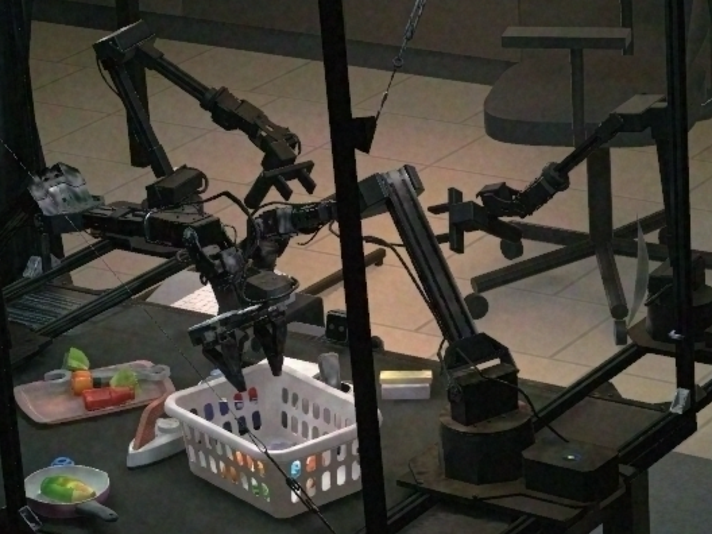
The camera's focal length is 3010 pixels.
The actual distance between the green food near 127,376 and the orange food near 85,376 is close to 0.06 m.
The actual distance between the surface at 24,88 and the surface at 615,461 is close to 1.30 m.
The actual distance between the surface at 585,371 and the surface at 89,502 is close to 2.45 m.
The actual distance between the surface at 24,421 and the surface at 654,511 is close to 1.69 m.
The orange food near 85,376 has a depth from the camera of 4.41 m.
